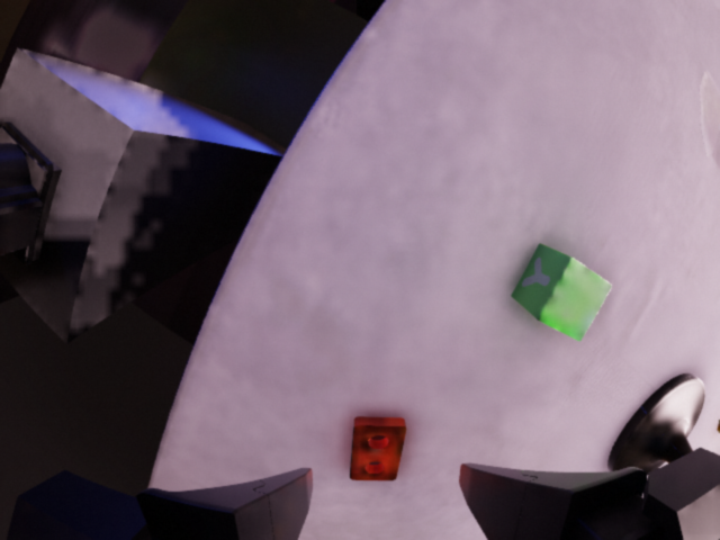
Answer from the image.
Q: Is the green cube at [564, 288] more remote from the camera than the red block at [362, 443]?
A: nope
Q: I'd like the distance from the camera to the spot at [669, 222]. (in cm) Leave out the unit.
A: 12.9
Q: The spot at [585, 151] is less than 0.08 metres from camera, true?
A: nope
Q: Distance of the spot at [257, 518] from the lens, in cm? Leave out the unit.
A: 6.7
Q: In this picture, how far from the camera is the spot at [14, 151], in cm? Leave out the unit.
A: 10.4
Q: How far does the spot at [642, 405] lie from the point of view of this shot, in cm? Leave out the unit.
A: 16.0
